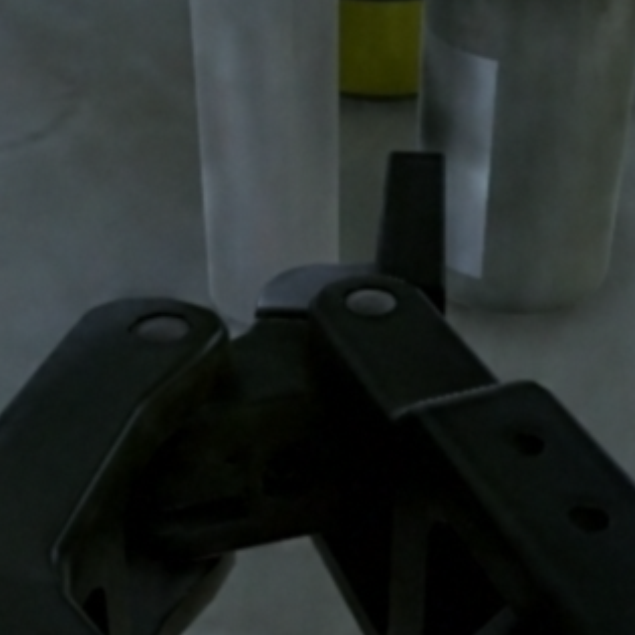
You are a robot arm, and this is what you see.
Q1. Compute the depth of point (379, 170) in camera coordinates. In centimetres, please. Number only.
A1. 32.3

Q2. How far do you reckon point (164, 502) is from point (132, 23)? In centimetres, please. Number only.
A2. 28.6

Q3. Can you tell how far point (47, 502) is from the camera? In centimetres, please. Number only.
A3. 9.8

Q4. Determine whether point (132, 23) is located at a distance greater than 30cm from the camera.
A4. yes

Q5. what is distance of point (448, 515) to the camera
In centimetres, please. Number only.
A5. 9.7

